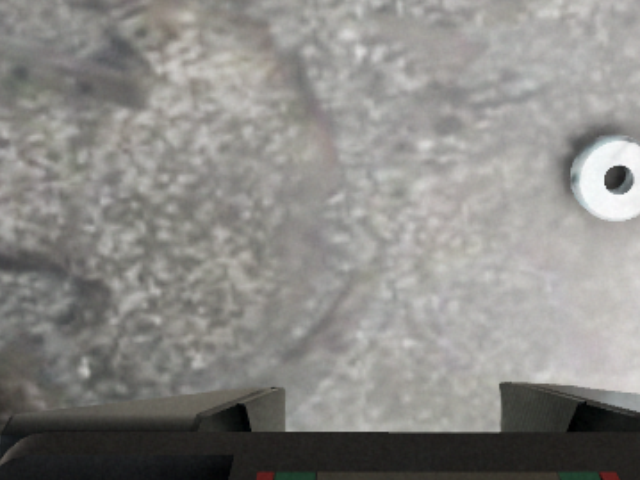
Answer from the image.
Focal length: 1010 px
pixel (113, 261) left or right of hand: Left
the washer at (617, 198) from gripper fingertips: 104 millimetres
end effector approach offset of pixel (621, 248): 89 millimetres
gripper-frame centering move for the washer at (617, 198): Right by 60 millimetres, up by 25 millimetres
